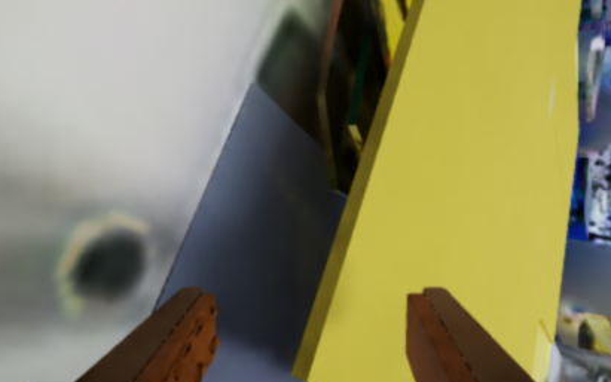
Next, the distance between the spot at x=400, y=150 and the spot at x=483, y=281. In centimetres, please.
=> 11.2 cm.
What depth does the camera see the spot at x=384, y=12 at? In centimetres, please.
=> 12.9 cm.
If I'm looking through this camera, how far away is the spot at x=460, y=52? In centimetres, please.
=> 13.5 cm.
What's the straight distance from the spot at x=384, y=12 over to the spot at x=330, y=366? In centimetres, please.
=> 10.5 cm.
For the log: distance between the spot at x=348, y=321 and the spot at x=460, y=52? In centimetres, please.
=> 9.7 cm.
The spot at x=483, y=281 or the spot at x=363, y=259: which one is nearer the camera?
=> The spot at x=363, y=259.
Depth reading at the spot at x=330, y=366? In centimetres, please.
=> 8.7 cm.
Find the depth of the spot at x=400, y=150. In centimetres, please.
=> 10.5 cm.
